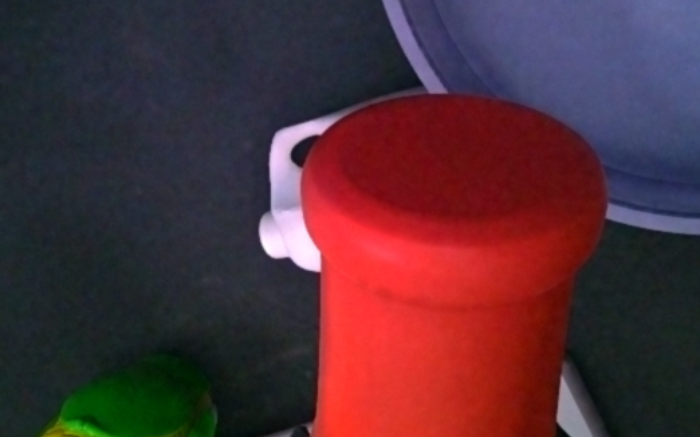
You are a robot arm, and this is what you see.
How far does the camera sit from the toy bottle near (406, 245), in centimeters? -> about 9.3 cm
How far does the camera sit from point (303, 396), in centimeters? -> about 30.9 cm
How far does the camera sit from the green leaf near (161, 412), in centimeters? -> about 28.7 cm
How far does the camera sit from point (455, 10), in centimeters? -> about 22.5 cm
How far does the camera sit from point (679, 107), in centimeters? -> about 22.6 cm
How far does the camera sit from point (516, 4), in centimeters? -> about 23.0 cm
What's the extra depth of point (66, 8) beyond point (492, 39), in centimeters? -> about 6.2 cm
